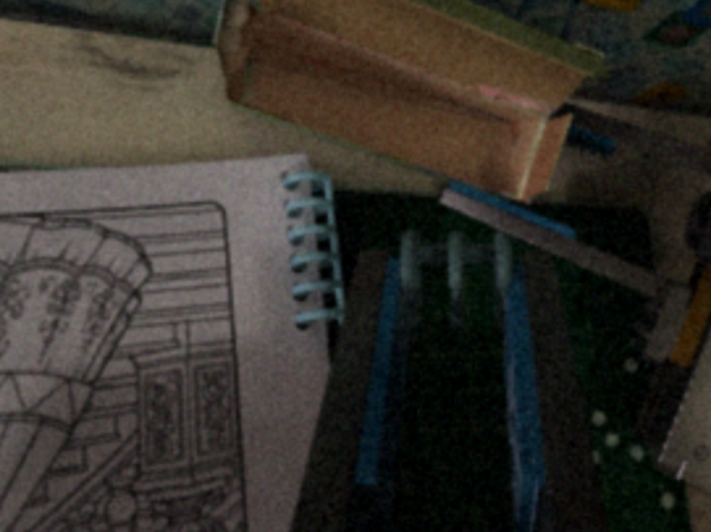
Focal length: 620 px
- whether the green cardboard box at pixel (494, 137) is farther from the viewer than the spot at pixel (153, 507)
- Yes
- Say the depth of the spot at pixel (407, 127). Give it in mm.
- 234 mm, roughly.
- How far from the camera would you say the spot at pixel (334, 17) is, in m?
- 0.170 m, roughly.
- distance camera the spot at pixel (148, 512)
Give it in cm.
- Close to 19.8 cm.
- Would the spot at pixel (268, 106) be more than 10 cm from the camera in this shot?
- Yes
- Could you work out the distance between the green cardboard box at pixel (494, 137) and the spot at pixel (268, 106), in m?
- Roughly 0.087 m.
